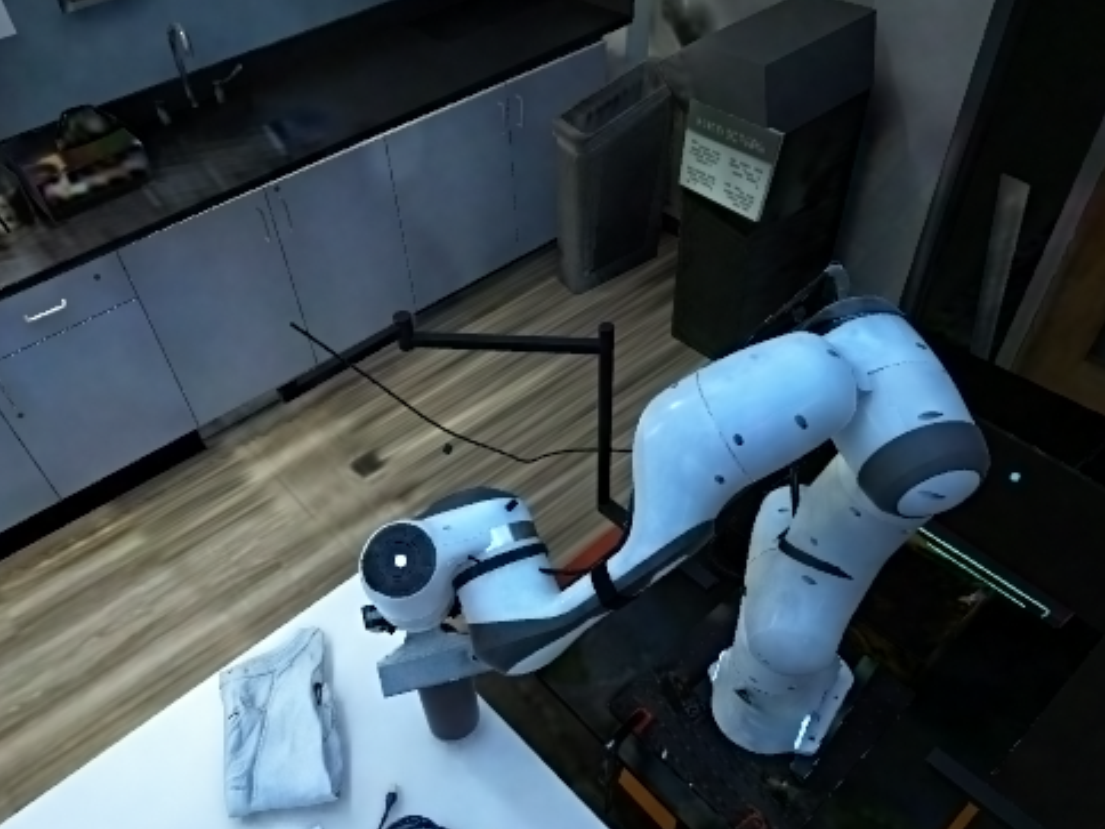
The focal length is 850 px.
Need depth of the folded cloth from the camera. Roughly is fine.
Roughly 1.3 meters.
